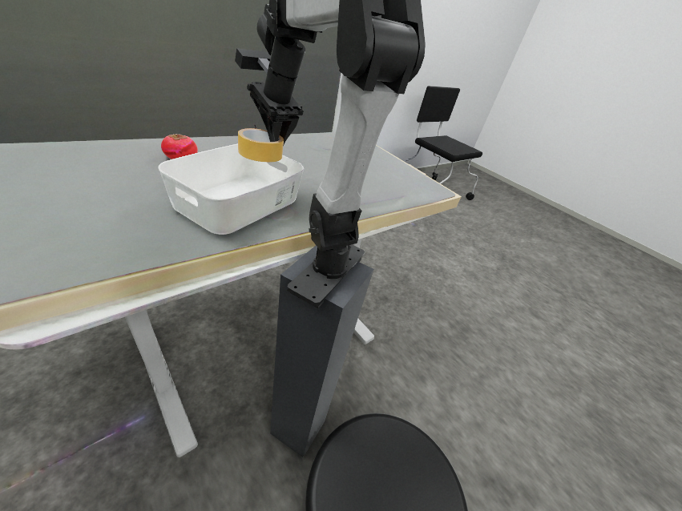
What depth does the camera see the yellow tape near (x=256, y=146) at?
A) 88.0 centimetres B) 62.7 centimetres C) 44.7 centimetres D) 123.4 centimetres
B) 62.7 centimetres
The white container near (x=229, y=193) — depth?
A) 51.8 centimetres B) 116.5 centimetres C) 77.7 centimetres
C) 77.7 centimetres
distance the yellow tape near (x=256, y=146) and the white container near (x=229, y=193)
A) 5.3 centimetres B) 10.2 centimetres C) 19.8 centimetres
C) 19.8 centimetres
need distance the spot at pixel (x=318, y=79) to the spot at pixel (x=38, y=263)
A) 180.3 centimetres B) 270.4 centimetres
A) 180.3 centimetres
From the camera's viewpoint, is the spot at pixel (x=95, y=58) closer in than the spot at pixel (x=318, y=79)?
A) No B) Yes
B) Yes
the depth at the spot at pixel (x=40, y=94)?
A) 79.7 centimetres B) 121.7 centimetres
B) 121.7 centimetres
